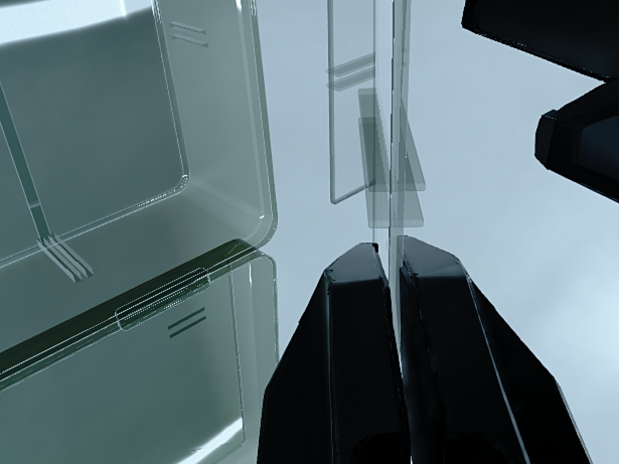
Weighing the spot at column 418, row 42 against the spot at column 461, row 140 for camera distance, the nearer is the spot at column 418, row 42.
The distance between the lens and the spot at column 443, row 376 is 6.4 cm.
The camera is separated from the spot at column 349, row 360 by 6.8 cm.
The spot at column 310, row 270 has a depth from the camera of 27.5 cm.
